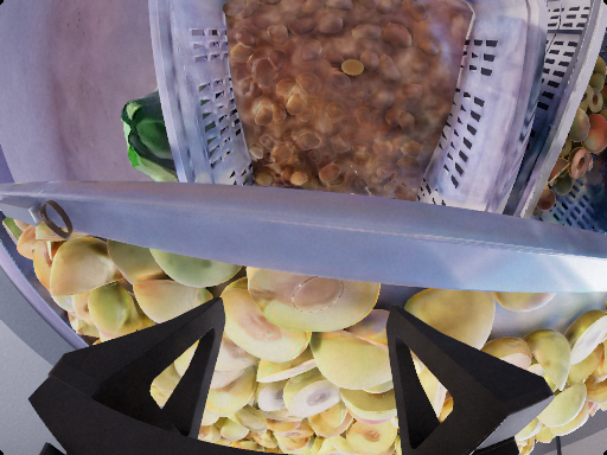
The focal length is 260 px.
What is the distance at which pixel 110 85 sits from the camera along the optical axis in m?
0.473

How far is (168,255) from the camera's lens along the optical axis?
0.397 ft

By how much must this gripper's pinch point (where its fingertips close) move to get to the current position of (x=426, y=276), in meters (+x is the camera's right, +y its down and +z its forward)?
(0.035, -0.024, -0.041)

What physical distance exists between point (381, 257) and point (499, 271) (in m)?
0.040

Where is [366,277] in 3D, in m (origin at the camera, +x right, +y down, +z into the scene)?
(0.019, 0.015, 0.074)

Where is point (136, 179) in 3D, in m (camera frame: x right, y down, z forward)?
(-0.492, -0.142, 0.648)

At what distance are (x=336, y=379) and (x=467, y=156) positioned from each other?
0.861 ft

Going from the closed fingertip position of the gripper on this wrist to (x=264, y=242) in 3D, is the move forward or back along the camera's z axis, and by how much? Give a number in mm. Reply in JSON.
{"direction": "back", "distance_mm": 38}

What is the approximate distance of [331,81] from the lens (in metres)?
0.291

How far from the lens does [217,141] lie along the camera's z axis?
1.039 feet

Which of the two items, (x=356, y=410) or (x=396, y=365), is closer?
(x=396, y=365)

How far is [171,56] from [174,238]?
22.8 centimetres

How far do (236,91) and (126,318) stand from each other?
1.025 feet

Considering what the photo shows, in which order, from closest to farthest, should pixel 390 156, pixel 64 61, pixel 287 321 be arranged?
pixel 287 321
pixel 390 156
pixel 64 61

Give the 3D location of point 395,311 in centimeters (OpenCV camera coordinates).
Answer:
(3.9, 3.5, 10.1)

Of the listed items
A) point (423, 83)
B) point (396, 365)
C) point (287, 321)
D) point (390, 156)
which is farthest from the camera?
point (390, 156)

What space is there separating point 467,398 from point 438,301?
9.3 cm

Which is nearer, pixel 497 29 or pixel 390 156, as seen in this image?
pixel 497 29

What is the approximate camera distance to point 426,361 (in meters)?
0.069

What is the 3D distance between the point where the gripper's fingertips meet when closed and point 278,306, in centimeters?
1.5

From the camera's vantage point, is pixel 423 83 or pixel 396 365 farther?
pixel 423 83

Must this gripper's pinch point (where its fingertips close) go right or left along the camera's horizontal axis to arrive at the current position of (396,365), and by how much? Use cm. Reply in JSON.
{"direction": "right", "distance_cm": 3.7}

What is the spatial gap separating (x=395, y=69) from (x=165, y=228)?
313 mm

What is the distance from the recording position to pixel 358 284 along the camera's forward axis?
0.111 meters

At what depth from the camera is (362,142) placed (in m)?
0.360

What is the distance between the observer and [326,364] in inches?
5.32

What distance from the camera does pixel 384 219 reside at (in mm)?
67
